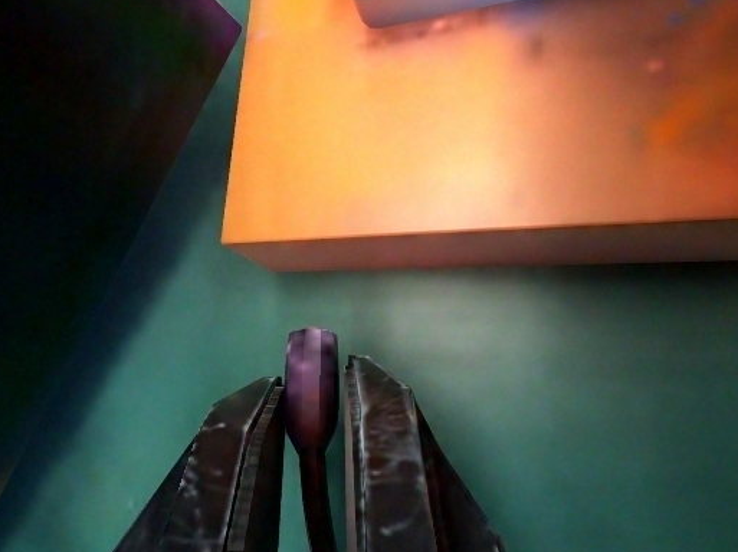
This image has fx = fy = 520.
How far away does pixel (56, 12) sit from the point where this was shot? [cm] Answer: 8.1 centimetres.
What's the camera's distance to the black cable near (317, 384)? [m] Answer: 0.082 metres.
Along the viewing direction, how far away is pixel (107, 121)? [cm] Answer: 9.5 centimetres.
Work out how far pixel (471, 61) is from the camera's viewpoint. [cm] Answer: 9.2 centimetres.
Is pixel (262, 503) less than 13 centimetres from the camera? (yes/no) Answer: Yes.
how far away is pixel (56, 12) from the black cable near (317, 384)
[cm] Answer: 7.2 centimetres.
